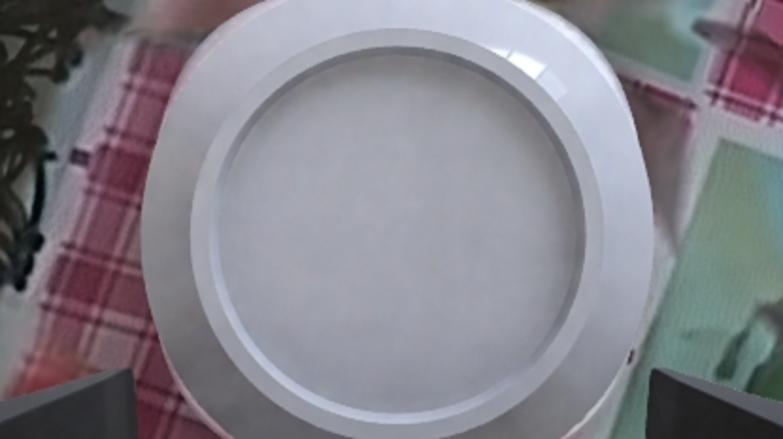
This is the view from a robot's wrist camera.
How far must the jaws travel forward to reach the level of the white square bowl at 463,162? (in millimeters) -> 6 millimetres.
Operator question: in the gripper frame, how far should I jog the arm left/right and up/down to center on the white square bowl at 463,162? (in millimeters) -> Right: 12 millimetres, up: 42 millimetres.
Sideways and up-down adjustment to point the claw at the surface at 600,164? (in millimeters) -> Right: 35 millimetres, up: 41 millimetres.
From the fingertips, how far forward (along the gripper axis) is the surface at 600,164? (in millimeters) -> 8 millimetres.
